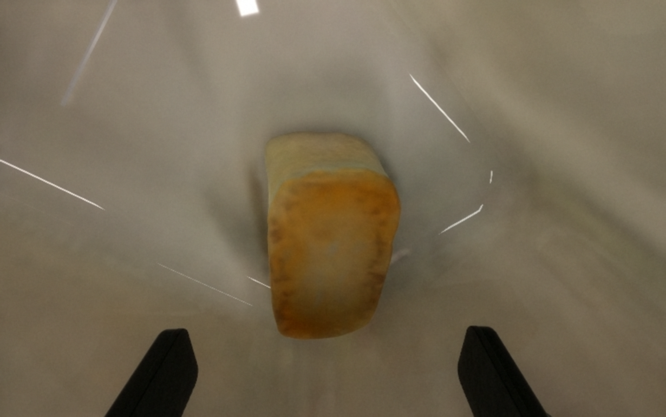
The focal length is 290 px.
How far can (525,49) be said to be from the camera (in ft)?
0.216

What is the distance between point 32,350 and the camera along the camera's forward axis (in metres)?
0.107

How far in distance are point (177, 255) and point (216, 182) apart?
0.175 ft

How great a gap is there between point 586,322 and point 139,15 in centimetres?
19.5

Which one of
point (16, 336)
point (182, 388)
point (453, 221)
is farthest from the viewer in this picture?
point (453, 221)

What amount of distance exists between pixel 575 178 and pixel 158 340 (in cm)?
13.6

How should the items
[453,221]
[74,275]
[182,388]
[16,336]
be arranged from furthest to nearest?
[453,221]
[74,275]
[16,336]
[182,388]

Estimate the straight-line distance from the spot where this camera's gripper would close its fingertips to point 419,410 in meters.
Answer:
0.079

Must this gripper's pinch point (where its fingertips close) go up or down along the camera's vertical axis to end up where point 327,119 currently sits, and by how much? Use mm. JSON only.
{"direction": "up", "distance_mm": 75}

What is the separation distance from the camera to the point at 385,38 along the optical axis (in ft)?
0.357

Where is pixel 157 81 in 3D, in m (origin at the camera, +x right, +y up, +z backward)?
(-0.068, 0.049, -0.113)

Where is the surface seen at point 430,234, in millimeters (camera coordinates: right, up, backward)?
(56, -15, -168)

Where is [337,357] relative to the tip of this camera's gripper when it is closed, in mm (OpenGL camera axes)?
(5, -57, -87)

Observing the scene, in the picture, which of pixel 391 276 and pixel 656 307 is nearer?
pixel 656 307

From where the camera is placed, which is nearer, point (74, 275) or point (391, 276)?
point (74, 275)

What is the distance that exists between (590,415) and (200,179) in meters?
0.174

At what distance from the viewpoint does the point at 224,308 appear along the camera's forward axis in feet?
0.567

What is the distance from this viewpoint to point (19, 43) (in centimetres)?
10.3

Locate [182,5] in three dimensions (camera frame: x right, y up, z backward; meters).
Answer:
(-0.051, 0.069, -0.100)

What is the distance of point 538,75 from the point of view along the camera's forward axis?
0.226 feet

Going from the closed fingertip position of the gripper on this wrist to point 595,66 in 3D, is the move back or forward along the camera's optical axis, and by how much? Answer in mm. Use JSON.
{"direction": "back", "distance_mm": 47}

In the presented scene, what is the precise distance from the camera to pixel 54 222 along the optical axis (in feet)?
0.439

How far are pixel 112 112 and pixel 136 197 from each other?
42mm

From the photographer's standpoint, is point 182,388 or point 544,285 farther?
point 544,285

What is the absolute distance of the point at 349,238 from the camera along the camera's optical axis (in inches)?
4.78

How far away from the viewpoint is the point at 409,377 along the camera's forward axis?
146mm

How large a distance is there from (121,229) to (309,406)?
0.140 meters
